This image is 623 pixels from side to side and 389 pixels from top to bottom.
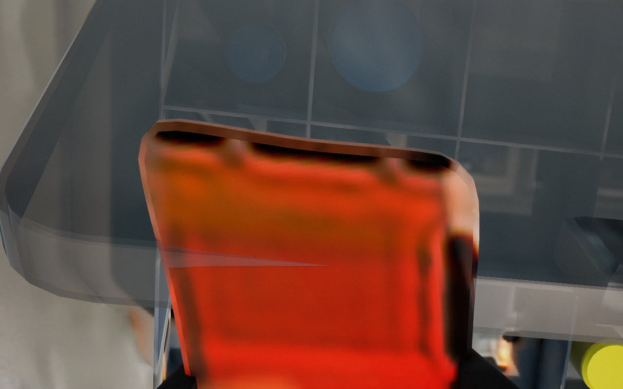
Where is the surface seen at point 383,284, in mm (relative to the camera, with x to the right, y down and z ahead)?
(10, 13, 100)

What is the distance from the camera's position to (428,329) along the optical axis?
10.3 centimetres

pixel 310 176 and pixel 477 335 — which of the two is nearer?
pixel 310 176

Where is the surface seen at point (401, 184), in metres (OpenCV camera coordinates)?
(0.012, -0.001, 0.094)

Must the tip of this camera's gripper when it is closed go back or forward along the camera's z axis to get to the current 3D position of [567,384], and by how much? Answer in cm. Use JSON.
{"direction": "forward", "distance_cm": 29.2}

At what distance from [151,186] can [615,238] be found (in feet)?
0.235

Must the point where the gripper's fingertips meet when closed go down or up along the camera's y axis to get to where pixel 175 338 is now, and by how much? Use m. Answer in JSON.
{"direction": "down", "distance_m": 0.048}

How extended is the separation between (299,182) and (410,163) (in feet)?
0.049

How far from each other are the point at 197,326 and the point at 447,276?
36 millimetres

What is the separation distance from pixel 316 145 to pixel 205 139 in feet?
0.047

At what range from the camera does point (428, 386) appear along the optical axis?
106 millimetres

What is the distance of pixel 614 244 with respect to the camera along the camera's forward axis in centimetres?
11.0

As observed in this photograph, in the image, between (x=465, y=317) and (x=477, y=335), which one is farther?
(x=477, y=335)

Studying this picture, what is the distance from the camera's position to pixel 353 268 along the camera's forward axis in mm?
99

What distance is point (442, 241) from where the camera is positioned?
9.8cm

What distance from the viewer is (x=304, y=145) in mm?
92

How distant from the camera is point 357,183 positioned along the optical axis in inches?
3.70

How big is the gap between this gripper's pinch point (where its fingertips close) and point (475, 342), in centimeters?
30.0

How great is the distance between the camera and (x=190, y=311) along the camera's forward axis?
0.100 meters

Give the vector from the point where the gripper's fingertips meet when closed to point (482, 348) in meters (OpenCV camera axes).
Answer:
(0.094, 0.057, 0.283)

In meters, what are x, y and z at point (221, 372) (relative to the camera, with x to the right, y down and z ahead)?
(-0.013, 0.026, 0.104)

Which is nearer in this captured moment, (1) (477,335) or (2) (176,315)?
(2) (176,315)

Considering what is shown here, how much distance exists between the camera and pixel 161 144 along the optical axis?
3.59 inches
